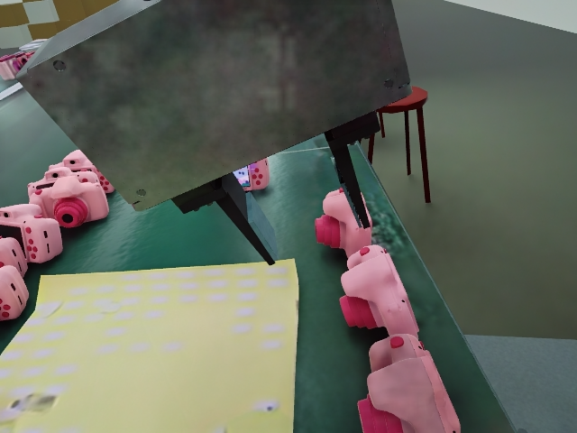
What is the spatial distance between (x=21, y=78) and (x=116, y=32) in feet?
0.148

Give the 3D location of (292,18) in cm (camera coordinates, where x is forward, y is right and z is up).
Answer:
(17.7, 0.2, 8.0)

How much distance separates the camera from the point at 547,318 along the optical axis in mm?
1314

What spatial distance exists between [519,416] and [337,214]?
457 millimetres

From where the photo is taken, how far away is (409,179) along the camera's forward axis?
215.3 centimetres

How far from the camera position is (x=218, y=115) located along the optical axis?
0.200 meters

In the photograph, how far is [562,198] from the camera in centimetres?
186.8

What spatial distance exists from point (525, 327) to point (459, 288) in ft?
0.751

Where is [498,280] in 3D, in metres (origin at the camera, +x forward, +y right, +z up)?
(1.475, 0.706, -0.217)

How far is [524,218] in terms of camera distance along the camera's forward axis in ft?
5.806

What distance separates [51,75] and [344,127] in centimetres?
13.1

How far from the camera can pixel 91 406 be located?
0.990ft

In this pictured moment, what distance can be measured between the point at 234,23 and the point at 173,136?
0.194ft

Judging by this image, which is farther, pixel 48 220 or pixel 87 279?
pixel 48 220

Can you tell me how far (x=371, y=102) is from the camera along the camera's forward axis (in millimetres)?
206

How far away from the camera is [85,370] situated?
32.9cm

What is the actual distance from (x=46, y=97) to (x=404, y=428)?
23.6cm

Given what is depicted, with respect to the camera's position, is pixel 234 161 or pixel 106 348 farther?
pixel 106 348

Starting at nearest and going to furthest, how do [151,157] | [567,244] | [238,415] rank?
[151,157] < [238,415] < [567,244]

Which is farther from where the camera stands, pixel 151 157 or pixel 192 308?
pixel 192 308

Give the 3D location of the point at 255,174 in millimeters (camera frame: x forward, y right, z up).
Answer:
(535, -40, 51)

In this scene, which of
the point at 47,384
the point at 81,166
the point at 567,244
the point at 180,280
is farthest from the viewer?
the point at 567,244

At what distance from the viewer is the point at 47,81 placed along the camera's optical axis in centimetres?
18.0
